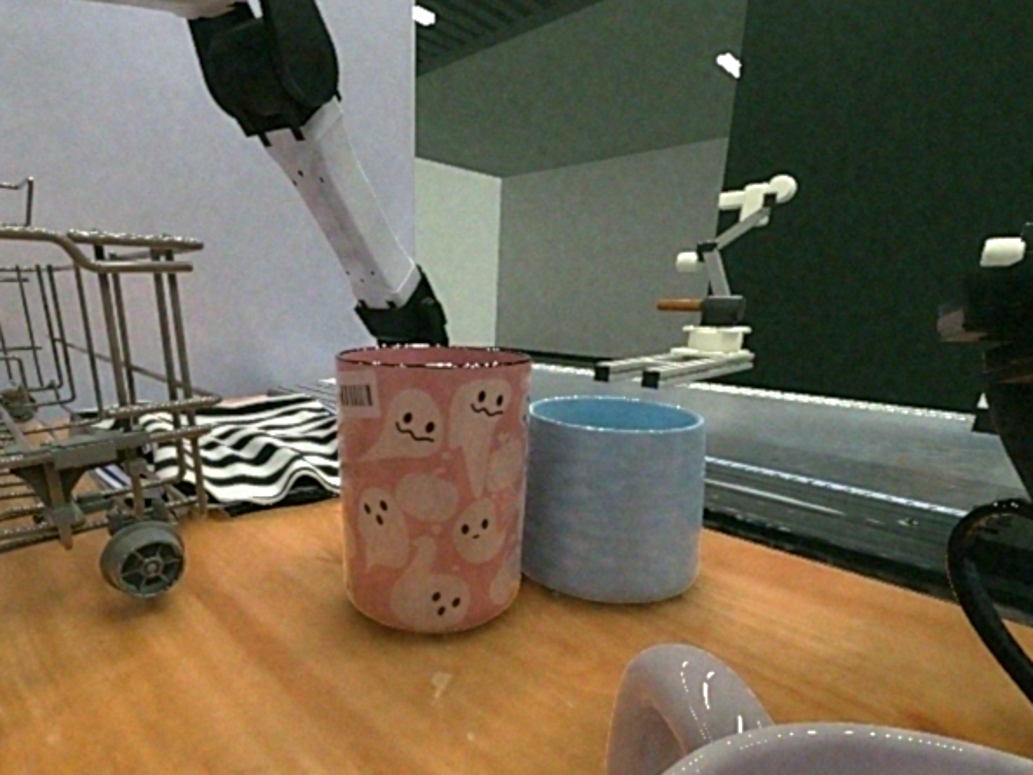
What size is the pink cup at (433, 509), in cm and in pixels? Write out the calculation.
Actual span ≈ 14.2 cm
Opposite edges: (433, 345), (433, 633)
Span in pixels = 633 − 345 = 288 px
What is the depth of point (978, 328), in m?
0.141
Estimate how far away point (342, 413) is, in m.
0.224
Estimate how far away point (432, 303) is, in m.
0.593
